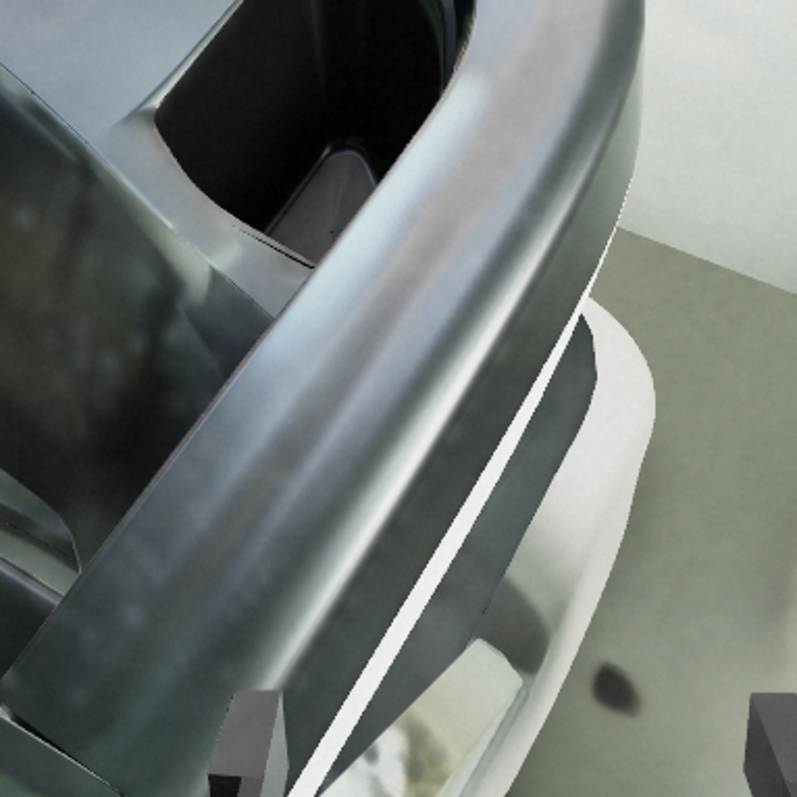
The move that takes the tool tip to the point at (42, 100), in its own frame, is 6.9 in left, 1.9 in up and 13.3 in forward.
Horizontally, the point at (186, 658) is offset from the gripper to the left.
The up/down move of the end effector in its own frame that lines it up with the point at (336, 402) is 1.5 in down.
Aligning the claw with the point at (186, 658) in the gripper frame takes 3.5 in left and 3.6 in down.
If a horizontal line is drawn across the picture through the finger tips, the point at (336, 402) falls above it.
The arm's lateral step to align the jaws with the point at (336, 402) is 1.9 in left.
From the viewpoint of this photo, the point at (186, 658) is 13.8 in away.
